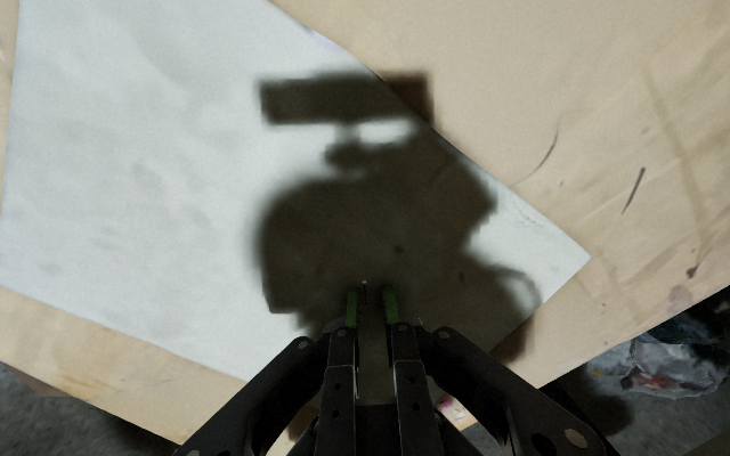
The depth of pixel (323, 227) is 13.9 cm.
Given pixel (144, 251) and pixel (135, 41), the farther one from the lens is pixel (144, 251).
From the look of it, pixel (447, 453) is 6.6 cm from the camera.
The segment joining pixel (414, 114) and pixel (57, 50) has a length of 17.8 cm.
The picture puts pixel (414, 114) at a depth of 11.8 cm.
The distance from the camera to pixel (379, 128) is 12.0 cm.
